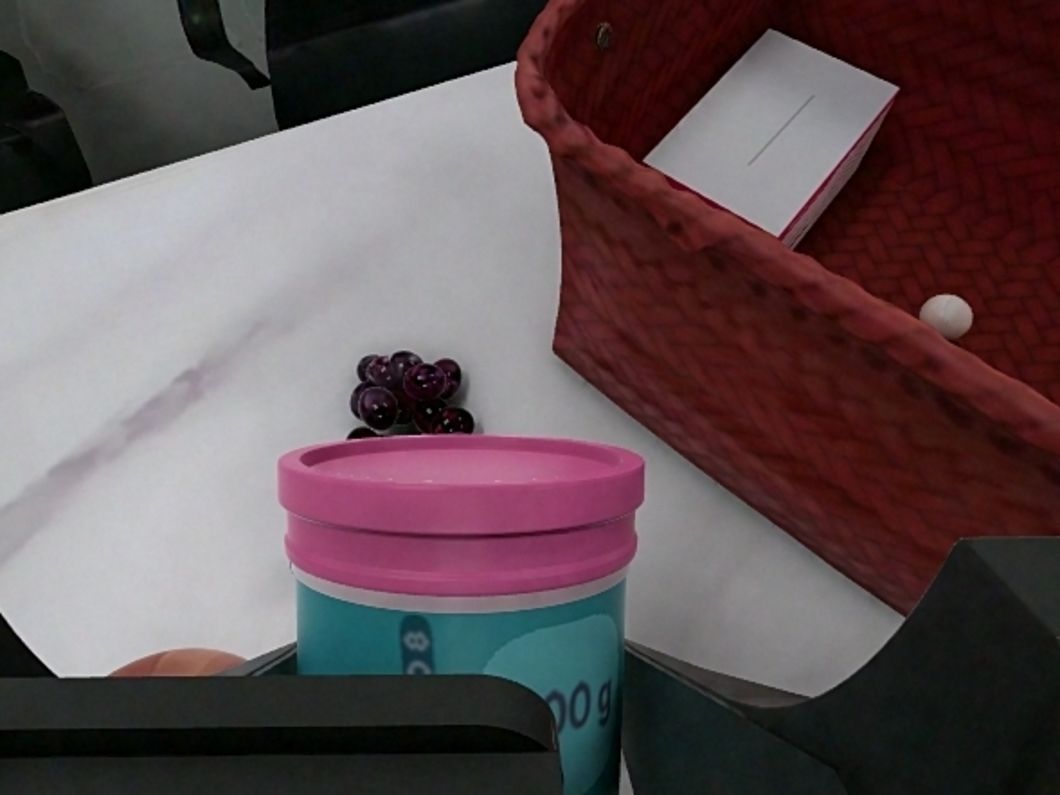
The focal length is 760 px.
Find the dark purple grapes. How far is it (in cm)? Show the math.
Position in the image: (393, 378)
Endpoints: (351, 396), (456, 392)
Span in the image = √((456 − 351)² + (396 − 392)²) = 105 px
True span ≈ 5.3 cm
Depth = focal length × true span ÷ span in the image = 760 × 5.3 ÷ 105 = 38.4 cm
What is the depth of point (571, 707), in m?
0.117
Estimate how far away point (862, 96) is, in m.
0.389
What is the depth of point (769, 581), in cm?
33.5
